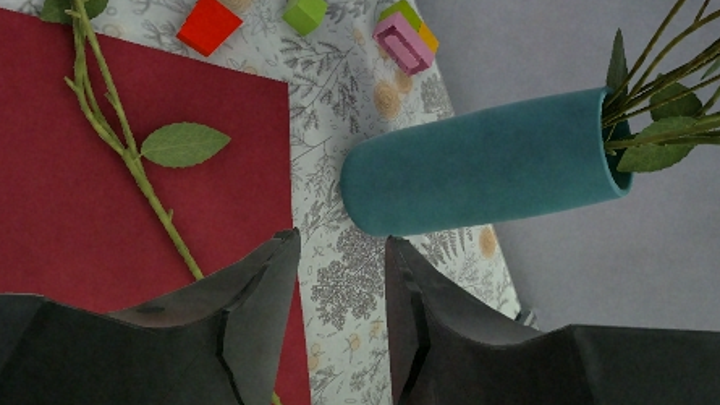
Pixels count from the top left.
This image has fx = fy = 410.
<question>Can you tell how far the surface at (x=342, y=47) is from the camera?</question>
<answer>approx. 39.8 centimeters</answer>
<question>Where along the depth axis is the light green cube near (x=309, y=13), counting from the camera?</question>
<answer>approx. 34.2 centimeters</answer>
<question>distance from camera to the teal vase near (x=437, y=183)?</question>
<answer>approx. 29.7 centimeters</answer>
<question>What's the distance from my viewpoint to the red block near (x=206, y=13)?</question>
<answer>approx. 29.8 centimeters</answer>
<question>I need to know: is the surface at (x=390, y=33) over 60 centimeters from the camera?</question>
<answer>no</answer>
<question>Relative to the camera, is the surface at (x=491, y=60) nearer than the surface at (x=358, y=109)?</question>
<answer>no</answer>
